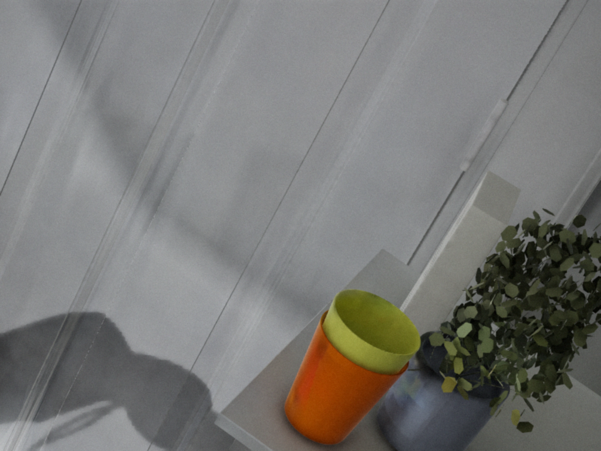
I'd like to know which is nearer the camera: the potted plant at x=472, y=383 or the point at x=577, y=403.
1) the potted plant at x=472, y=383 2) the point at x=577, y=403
1
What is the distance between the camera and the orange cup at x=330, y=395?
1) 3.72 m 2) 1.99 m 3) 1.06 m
3
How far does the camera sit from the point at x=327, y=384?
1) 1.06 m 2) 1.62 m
1
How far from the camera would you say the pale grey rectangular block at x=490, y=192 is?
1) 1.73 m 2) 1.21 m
2
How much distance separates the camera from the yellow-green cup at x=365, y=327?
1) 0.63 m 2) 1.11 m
2
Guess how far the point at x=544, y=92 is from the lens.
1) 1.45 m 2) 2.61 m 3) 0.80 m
1
